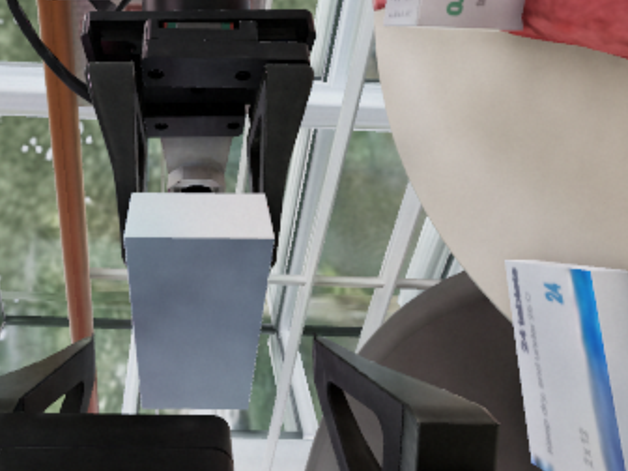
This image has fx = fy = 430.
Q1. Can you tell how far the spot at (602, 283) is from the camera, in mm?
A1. ~276mm

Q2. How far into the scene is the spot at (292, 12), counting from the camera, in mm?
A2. ~172mm

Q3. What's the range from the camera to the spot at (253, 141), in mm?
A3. ~195mm

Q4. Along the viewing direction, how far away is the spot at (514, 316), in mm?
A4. ~327mm

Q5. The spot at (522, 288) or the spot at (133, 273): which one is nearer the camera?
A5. the spot at (133, 273)

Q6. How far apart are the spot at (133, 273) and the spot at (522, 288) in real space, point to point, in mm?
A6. ~242mm

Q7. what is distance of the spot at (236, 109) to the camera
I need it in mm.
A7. ~201mm

